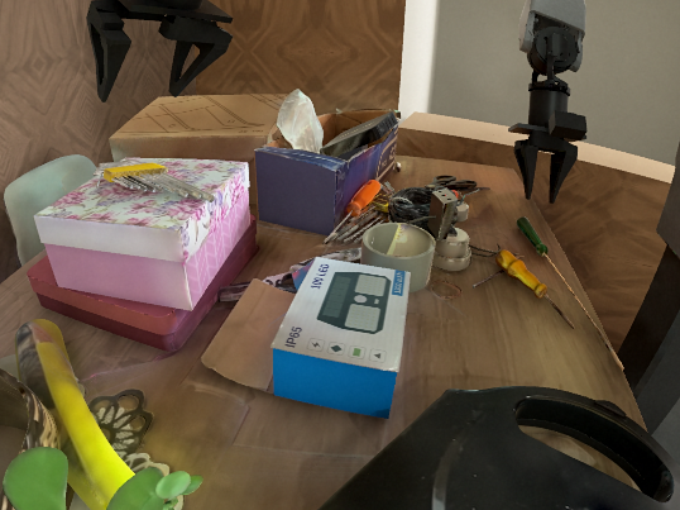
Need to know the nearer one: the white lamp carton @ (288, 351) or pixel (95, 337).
The white lamp carton @ (288, 351)

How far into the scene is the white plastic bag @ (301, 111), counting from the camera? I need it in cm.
~66.2 cm

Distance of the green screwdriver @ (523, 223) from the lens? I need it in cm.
~61.3 cm

